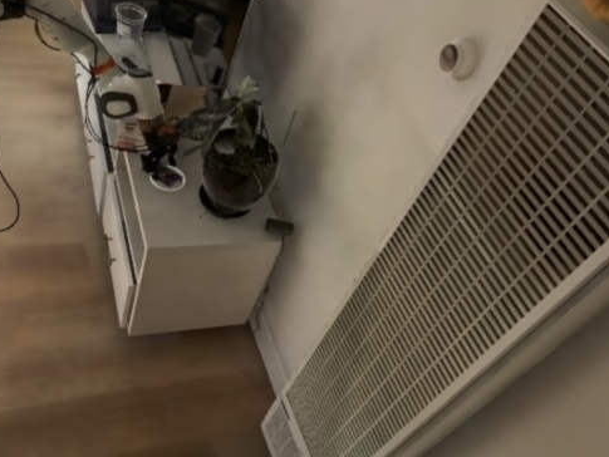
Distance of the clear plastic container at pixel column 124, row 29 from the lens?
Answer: I'd say 231 centimeters.
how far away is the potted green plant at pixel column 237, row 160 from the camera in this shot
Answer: Somewhere near 184 centimeters.
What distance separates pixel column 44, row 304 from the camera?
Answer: 218 centimeters.
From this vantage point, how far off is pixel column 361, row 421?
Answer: The depth is 151 centimeters.
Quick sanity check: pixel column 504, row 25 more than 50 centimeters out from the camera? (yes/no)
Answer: Yes
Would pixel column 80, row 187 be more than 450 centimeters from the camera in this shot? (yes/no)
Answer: No
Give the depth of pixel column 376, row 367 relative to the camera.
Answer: 143 centimeters from the camera.
